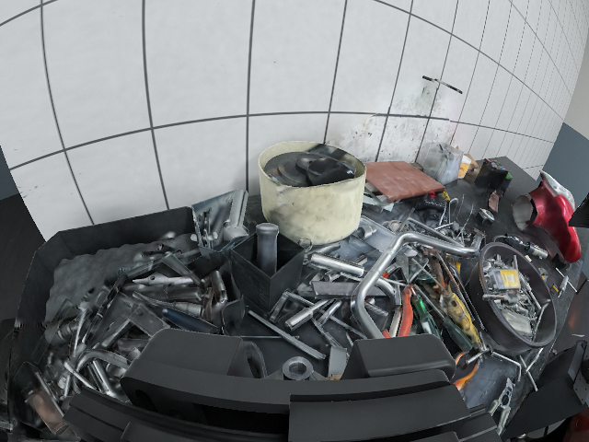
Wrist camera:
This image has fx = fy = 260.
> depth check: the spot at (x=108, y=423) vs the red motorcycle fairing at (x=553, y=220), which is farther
The red motorcycle fairing at (x=553, y=220)
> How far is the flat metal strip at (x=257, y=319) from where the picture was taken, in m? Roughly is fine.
Around 0.39 m
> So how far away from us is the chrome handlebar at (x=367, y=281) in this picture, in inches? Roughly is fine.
Around 16 in
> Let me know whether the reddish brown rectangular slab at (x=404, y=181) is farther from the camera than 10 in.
Yes
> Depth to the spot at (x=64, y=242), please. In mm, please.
Around 376 mm
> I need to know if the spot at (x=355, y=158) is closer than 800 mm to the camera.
Yes
